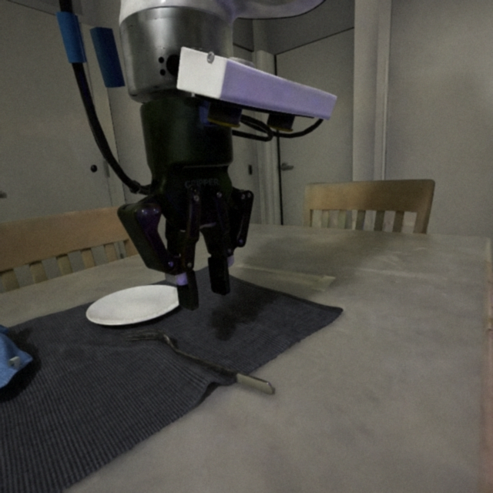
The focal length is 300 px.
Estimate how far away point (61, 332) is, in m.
0.41
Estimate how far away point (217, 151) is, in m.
0.24
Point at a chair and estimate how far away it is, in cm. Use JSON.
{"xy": [341, 199], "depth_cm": 106.4}
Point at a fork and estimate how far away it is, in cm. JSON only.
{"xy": [264, 385], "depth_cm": 27.0}
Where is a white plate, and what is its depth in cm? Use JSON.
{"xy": [136, 308], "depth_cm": 46.3}
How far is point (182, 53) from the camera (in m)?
0.17
